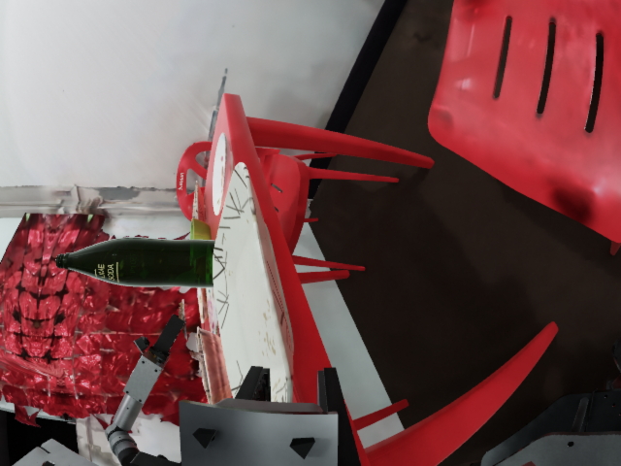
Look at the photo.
The white square plate located at (252, 308) and the red chair located at (290, 177) sit about seventy centimetres from each other.
The vector from the spot at (476, 32) to the green soda bottle located at (147, 267) has a length of sixty-four centimetres.
The range from the camera to the white square plate located at (252, 308) is twenty-five centimetres.
Of the pair the red chair located at (290, 177) and the green soda bottle located at (147, 267), the one farther out is the red chair.
A straight line from the spot at (505, 442) to the spot at (218, 307) would be seventy-four centimetres long.
Between the spot at (565, 116) and the spot at (31, 316), the lens is nearest to the spot at (565, 116).
Looking through the camera, the spot at (218, 307) is about thirty-two centimetres away.
The distance separating the spot at (565, 116) and the spot at (298, 444) is roughly forty-two centimetres.
